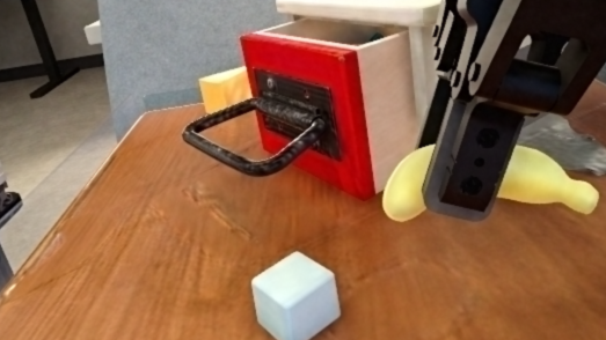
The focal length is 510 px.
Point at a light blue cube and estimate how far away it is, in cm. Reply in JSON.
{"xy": [282, 308], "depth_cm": 18.6}
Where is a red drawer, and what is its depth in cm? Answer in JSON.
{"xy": [347, 112], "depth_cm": 26.7}
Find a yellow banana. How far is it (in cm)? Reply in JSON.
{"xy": [538, 170], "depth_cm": 16.7}
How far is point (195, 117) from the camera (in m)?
0.464
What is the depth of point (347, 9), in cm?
30.1
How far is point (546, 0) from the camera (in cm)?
10.9
